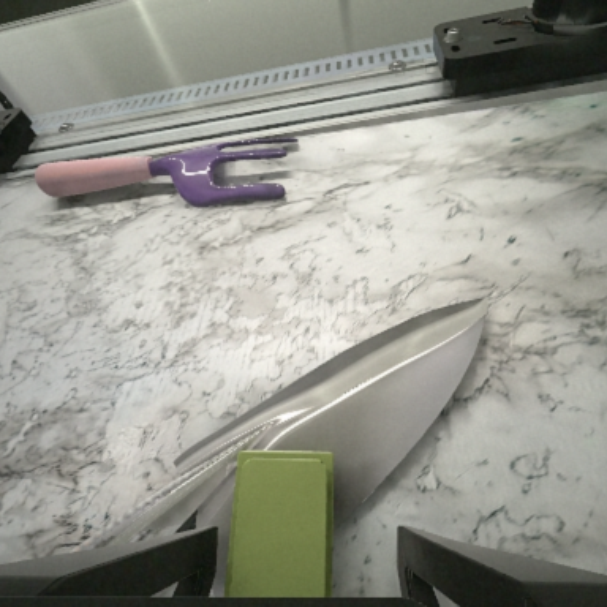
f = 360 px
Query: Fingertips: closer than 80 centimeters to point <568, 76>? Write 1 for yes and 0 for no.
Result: 1
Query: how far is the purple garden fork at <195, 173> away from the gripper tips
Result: 24.9 centimeters
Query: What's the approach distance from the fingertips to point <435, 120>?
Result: 14.1 centimeters
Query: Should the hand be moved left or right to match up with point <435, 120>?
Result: right
